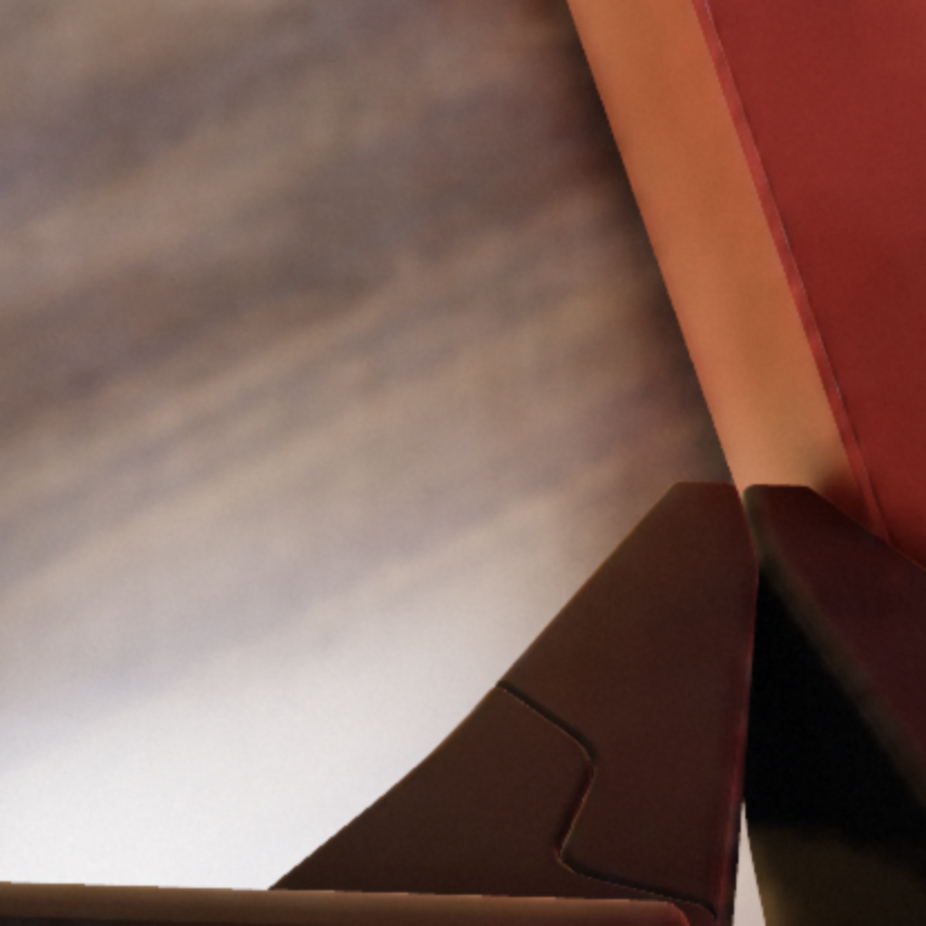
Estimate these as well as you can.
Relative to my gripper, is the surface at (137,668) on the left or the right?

Left, as far as I can tell.

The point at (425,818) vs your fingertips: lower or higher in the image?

The point at (425,818) is lower in the image.

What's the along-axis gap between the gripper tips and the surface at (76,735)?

0.008 m more.

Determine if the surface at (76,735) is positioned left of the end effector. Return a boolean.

true

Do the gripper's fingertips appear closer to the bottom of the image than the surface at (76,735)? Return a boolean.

False.

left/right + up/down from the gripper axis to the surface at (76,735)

The sideways and vertical offset from the gripper's axis to the surface at (76,735) is 0.046 m left and 0.020 m down.

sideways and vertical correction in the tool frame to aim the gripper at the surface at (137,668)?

To center the surface at (137,668) on the tool axis, the gripper moves 0.042 m left and 0.015 m down.

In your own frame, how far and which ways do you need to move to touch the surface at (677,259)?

0.003 m left, 0.014 m up and 0.018 m forward from the fingertips.

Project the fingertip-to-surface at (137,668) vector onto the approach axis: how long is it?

Close to 0.010 m.

